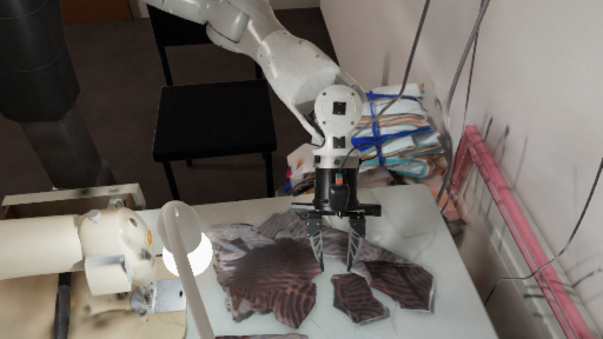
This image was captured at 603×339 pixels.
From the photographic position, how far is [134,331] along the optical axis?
0.730m

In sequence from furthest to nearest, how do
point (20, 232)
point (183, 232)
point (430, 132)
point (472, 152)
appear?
point (430, 132) → point (472, 152) → point (20, 232) → point (183, 232)

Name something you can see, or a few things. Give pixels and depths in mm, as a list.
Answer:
- patterned fabric strip (415, 281): 788 mm
- beige sewing machine bed (165, 290): 784 mm
- short fabric offcut (359, 300): 765 mm
- black chair (179, 125): 1558 mm

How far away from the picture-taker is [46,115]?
3.076 feet

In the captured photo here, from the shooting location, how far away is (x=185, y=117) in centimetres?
159.2

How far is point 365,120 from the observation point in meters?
1.164

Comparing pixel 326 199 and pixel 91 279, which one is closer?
pixel 91 279

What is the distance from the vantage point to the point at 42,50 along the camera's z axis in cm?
84.1

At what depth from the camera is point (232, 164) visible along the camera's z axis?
6.827 feet

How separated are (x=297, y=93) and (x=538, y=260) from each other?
527 mm

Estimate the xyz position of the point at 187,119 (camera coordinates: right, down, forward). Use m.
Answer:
(-0.408, -0.180, 1.582)

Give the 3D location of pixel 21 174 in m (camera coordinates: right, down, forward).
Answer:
(-1.288, 0.024, 2.028)

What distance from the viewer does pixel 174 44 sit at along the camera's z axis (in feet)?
5.295

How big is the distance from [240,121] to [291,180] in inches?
16.57

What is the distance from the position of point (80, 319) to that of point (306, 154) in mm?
718

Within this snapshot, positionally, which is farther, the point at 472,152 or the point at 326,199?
the point at 472,152

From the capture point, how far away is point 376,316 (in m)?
0.740

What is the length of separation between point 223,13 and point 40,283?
59.4 centimetres
